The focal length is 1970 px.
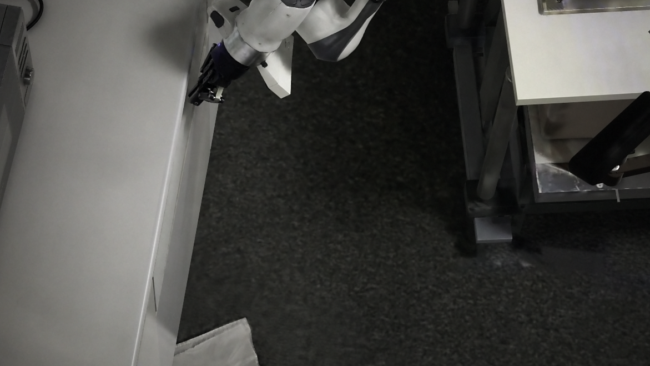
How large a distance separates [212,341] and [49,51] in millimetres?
957

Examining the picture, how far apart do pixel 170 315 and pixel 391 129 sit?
848 mm

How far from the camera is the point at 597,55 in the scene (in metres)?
3.67

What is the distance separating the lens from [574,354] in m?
4.21

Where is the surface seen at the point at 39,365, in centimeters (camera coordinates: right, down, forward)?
(-46.4, 29.5, 319.7)

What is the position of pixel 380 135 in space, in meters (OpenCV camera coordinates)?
(0.124, -0.106, 4.415)

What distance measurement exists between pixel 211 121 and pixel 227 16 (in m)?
0.80

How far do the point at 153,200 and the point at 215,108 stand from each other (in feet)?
2.92

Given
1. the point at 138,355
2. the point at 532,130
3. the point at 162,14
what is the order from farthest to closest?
the point at 532,130, the point at 162,14, the point at 138,355

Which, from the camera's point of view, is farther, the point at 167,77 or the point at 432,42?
the point at 432,42

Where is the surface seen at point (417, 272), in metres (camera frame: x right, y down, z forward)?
(0.201, 0.194, 4.275)

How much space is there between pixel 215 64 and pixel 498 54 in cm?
82.9

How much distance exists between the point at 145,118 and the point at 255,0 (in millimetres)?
290

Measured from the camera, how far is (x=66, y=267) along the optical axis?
10.738 ft

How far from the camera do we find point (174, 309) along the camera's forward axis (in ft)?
12.72

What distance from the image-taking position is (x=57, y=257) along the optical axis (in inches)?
129.15

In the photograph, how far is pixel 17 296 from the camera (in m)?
3.25

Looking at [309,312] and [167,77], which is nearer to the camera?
[167,77]

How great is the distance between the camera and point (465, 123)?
430.0 cm

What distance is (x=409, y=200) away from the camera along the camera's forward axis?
4.35 m

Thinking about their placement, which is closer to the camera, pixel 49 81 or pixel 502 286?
pixel 49 81

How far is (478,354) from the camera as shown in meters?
4.20

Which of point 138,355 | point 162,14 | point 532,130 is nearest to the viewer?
point 138,355
